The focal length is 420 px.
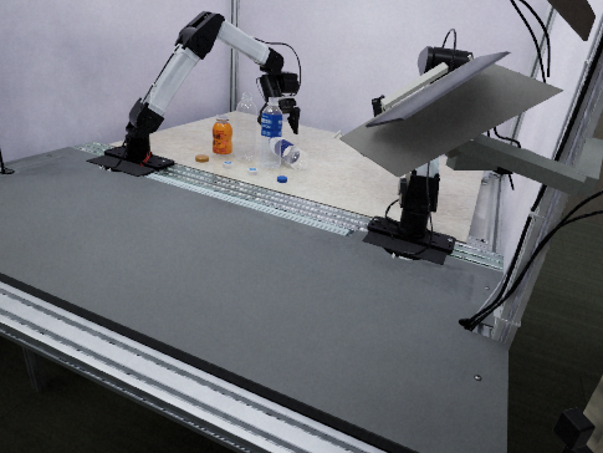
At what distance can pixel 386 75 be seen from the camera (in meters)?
1.601

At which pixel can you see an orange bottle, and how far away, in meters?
[224, 125], 1.301 meters

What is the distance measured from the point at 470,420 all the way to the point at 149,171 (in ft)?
3.201

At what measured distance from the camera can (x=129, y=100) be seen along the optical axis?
4.698 feet

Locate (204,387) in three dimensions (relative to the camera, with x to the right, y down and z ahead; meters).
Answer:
(-0.121, 0.203, 0.550)

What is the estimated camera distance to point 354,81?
5.459 feet

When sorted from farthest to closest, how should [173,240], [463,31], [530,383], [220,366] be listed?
1. [530,383]
2. [463,31]
3. [173,240]
4. [220,366]

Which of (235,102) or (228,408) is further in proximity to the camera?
(235,102)

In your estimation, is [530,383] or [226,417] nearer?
[226,417]

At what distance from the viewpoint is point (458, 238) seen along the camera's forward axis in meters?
0.973

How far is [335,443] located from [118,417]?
111.4cm

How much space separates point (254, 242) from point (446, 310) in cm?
40.2

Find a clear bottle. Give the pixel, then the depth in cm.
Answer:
(294,154), 126.4 cm

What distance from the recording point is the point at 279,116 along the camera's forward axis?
1210mm

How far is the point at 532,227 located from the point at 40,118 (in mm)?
1232

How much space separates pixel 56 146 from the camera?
1250mm

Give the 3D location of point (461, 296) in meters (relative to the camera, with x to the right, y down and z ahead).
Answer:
(0.299, 0.130, 0.763)

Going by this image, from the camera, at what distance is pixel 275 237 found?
90.7cm

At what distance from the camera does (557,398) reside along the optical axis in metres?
1.534
